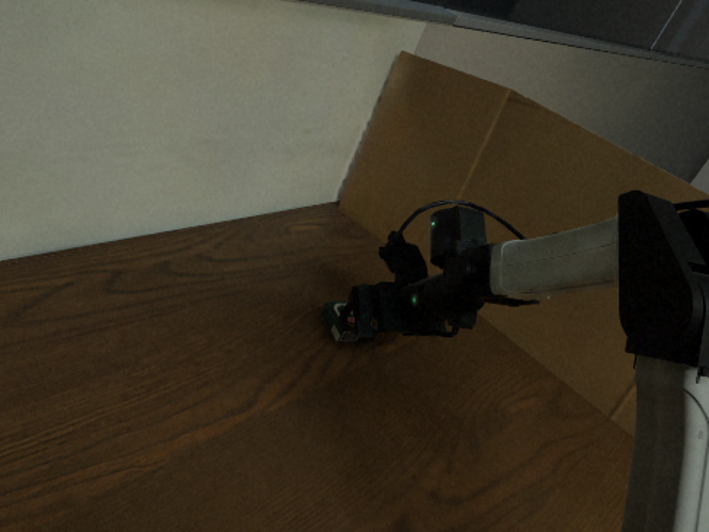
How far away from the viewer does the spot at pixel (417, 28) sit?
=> 114.7 cm
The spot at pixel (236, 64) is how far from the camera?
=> 88.1 cm
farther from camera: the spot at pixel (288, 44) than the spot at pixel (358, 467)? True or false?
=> true
